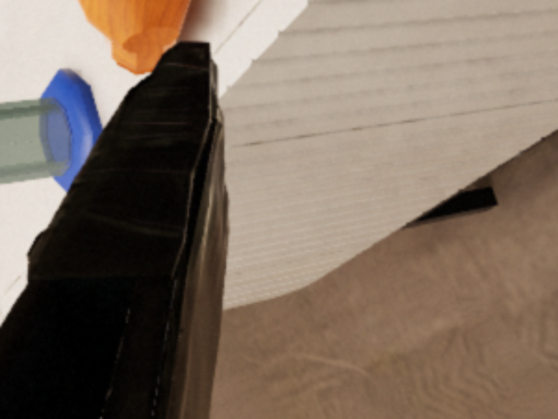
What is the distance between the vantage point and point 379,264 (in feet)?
3.818

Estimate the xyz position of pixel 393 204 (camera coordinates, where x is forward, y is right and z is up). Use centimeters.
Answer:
(80.4, 8.1, 0.3)

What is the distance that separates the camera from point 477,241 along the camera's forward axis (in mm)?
1023

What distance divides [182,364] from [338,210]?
0.682m

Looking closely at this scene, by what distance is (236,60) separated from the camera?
458 millimetres

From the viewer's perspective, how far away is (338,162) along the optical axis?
64.0 cm

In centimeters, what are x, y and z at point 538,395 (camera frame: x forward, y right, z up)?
(98.5, 22.4, -16.1)

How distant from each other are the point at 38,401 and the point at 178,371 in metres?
0.012

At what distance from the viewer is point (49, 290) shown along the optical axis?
86 millimetres

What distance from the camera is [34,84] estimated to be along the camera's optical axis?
26.11 inches

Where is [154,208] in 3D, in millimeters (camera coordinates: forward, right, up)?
(91, -10, 0)

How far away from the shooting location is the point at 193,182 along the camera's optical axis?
0.093 meters

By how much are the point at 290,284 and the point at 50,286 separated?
0.913 m

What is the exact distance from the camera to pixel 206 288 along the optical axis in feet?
0.312

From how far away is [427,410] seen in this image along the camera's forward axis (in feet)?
3.714
